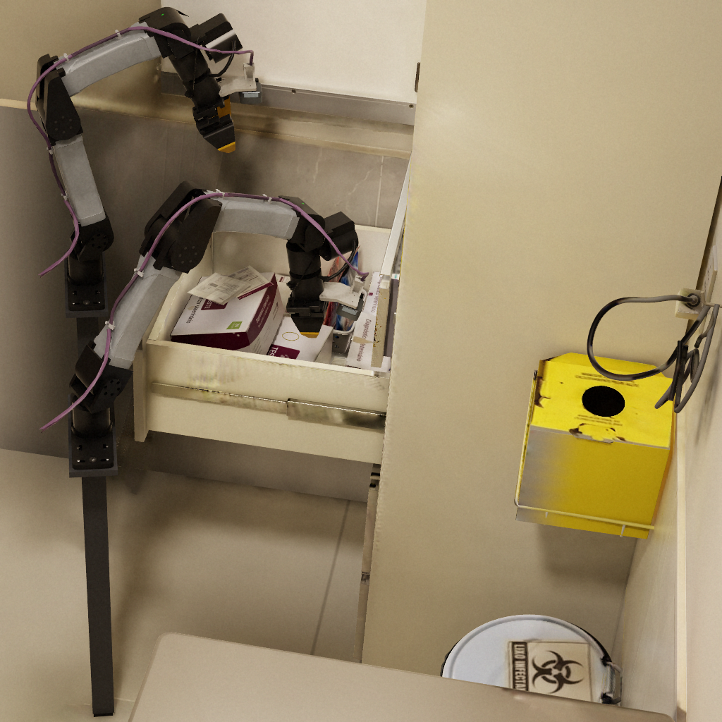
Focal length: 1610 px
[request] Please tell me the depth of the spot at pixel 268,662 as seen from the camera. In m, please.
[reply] 2.1
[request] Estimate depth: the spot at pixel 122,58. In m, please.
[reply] 2.9
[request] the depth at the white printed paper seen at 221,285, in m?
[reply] 3.1
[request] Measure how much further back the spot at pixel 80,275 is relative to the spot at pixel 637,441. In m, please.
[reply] 0.5
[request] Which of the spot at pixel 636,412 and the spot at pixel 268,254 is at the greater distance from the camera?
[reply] spot at pixel 268,254
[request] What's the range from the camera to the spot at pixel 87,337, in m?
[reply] 3.2
